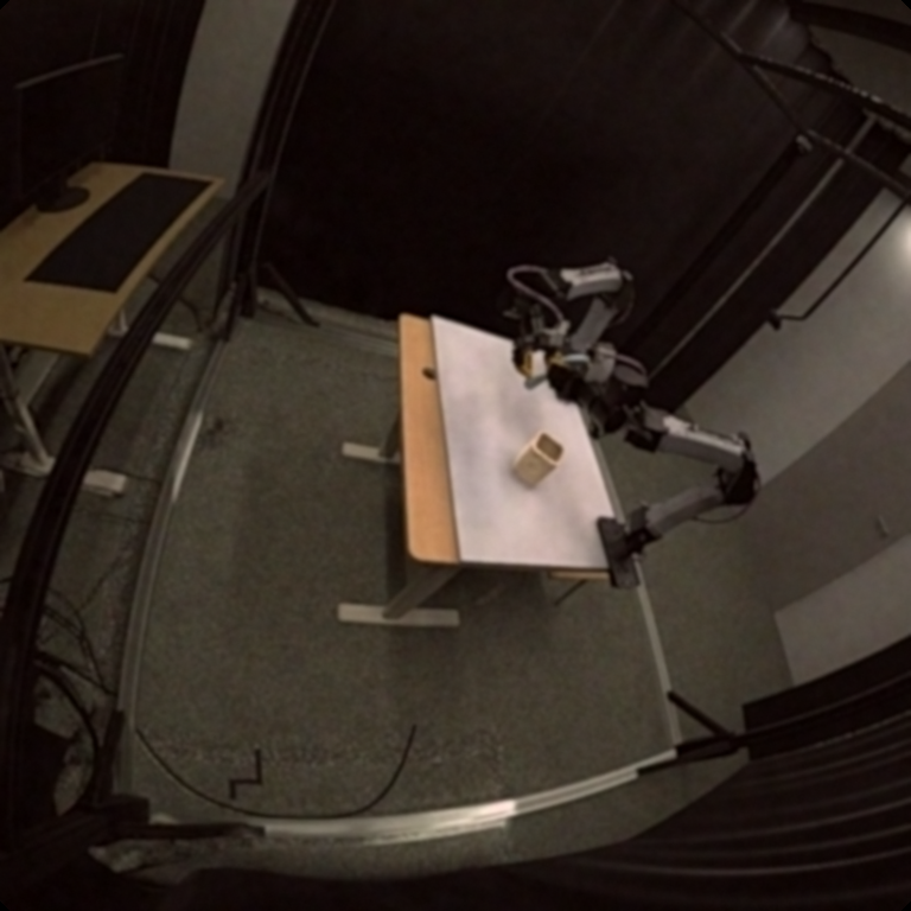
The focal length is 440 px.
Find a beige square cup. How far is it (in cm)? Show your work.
Position in the image: (532, 472)
Endpoints: (521, 479), (556, 440)
Span in the image = √((556 − 521)² + (479 − 440)²) = 52 px
Physical span ≈ 12.8 cm
Depth = focal length × physical span / span in the image = 440 × 12.8 / 52 = 108.3 cm
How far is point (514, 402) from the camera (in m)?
1.247
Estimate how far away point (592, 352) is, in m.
0.805
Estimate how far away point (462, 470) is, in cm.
100.5
